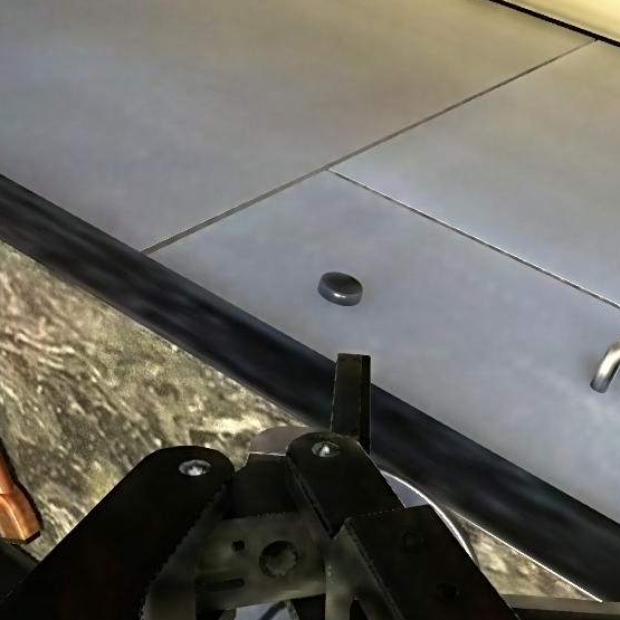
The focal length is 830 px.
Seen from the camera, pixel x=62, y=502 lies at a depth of 392 mm.
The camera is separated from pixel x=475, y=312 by 394 mm.
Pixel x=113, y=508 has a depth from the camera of 104 mm.
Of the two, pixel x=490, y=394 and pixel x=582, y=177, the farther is pixel x=582, y=177.
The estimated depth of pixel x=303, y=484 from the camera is 111 mm.
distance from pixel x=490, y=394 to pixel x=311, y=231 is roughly 135 mm
